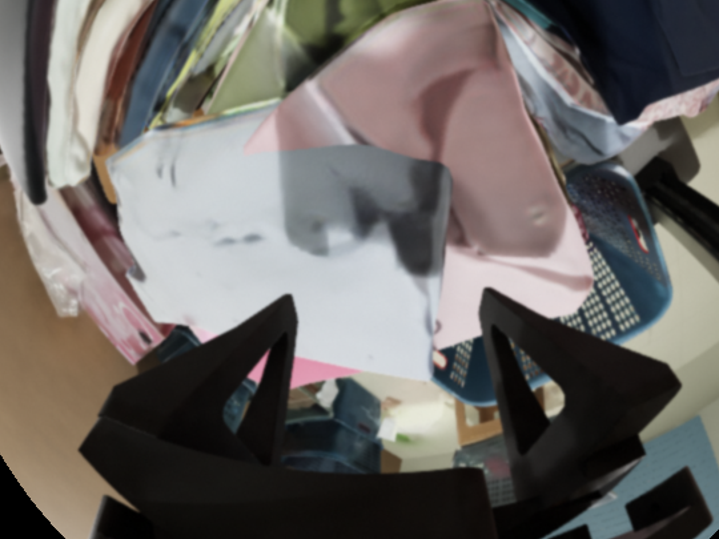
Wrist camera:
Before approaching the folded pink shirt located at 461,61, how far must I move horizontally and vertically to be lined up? I'd say 0.025 m to the right and 0.086 m up.
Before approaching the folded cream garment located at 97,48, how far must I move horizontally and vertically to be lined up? I'd say 0.176 m to the left and 0.127 m up.
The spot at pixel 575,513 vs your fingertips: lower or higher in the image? The spot at pixel 575,513 is lower in the image.
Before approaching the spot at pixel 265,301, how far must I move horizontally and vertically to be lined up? I'd say 0.067 m to the left and 0.031 m down.
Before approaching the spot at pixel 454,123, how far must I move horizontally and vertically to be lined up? I'd say 0.024 m to the right and 0.064 m up.
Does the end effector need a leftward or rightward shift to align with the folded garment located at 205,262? Should be left.
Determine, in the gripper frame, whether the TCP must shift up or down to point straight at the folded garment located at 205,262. In the gripper's own frame, the vertical direction toward the folded garment located at 205,262 is down.
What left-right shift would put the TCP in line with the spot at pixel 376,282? 0.005 m to the left.
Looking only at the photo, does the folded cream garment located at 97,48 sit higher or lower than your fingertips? The folded cream garment located at 97,48 is higher in the photo.
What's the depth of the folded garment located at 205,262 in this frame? Estimated at 0.162 m.
